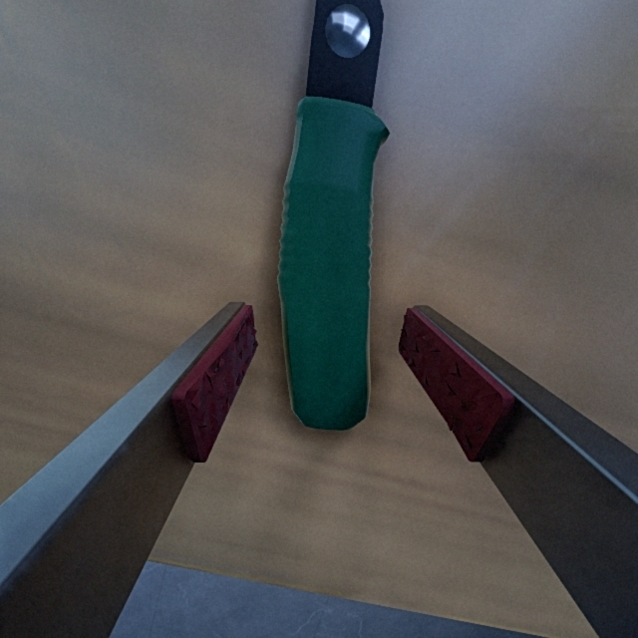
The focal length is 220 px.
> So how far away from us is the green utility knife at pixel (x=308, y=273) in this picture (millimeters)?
approx. 69 mm
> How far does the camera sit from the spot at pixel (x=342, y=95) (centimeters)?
approx. 6.8 cm
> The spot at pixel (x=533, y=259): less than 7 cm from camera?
no
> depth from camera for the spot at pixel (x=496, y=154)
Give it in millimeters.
approx. 81 mm
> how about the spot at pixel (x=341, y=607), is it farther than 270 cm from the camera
no
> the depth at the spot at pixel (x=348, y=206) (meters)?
approx. 0.066 m
